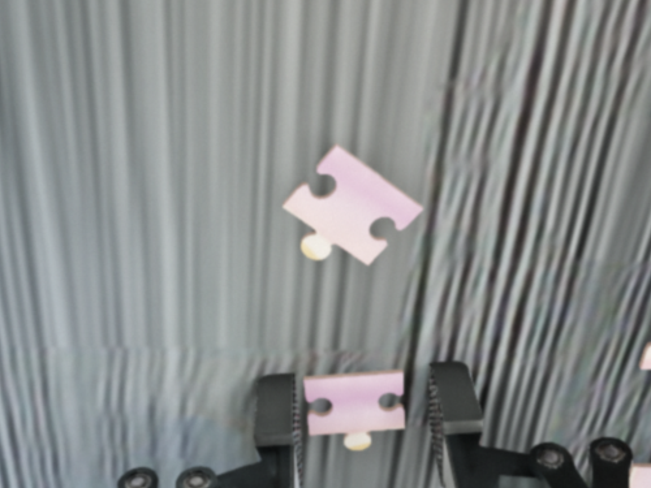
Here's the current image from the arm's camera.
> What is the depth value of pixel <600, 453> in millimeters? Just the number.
155
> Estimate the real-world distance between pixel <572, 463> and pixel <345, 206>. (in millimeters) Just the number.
61
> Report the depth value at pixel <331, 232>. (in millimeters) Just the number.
160
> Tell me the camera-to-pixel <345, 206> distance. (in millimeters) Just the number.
157
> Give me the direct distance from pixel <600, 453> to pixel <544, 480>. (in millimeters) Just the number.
12
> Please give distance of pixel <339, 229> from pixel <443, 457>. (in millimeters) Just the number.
50
